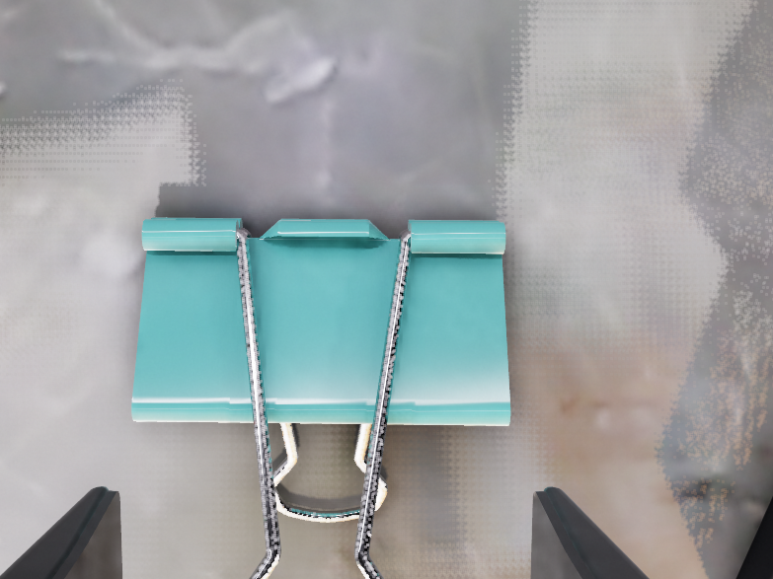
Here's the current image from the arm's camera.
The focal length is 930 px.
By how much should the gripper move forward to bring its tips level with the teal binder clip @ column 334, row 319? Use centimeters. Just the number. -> 2.9
